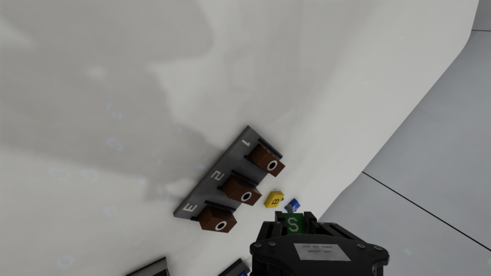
Is the yellow block at pixel (271, 203) rightward of where the gripper currently is? Format: JSON
=> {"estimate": false}
How deep is the yellow block at pixel (271, 203) relative to the fingertips, in the gripper's pointing direction? Use inches. Roughly is fine. Format: JSON
=> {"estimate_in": 3}
